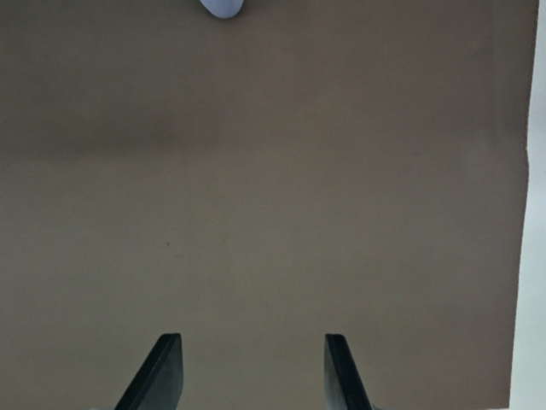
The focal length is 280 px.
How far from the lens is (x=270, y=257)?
44.5 cm

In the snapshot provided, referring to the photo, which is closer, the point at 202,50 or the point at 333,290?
the point at 202,50

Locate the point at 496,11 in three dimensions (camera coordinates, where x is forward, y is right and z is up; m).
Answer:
(0.404, 0.318, 0.275)

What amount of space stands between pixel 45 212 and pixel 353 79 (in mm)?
505

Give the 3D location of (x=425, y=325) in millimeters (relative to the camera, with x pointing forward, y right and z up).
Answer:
(469, 252, -198)

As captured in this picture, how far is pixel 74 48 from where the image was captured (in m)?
0.406

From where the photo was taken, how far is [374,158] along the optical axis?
428 mm

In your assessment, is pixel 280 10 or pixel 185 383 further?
pixel 185 383

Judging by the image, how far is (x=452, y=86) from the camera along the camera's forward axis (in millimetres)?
417

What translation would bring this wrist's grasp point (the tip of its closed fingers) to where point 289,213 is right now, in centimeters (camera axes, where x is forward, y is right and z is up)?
(33.6, 3.2, 3.9)

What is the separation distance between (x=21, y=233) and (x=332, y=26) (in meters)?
0.558

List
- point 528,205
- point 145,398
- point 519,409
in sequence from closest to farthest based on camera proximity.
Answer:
point 145,398 → point 528,205 → point 519,409

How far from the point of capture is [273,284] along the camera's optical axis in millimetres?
451

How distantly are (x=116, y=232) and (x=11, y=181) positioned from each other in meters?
0.171

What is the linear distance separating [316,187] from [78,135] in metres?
0.365

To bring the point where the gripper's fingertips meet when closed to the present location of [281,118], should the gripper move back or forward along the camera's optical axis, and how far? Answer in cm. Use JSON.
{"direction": "forward", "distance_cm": 31.6}

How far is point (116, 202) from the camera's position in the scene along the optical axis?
435 millimetres

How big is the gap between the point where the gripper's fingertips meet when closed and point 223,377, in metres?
0.446

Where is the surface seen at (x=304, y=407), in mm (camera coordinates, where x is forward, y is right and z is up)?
(481, 54, -344)

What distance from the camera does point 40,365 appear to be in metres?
0.467

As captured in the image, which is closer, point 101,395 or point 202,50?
point 202,50

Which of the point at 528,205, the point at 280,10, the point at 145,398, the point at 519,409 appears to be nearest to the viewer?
the point at 145,398

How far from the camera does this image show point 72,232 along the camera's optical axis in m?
0.440

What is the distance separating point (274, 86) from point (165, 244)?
0.290 meters

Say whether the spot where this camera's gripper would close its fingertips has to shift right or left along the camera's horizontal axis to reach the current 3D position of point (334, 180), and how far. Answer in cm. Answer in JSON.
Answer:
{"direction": "right", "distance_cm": 10.1}

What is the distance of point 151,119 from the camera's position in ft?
1.374
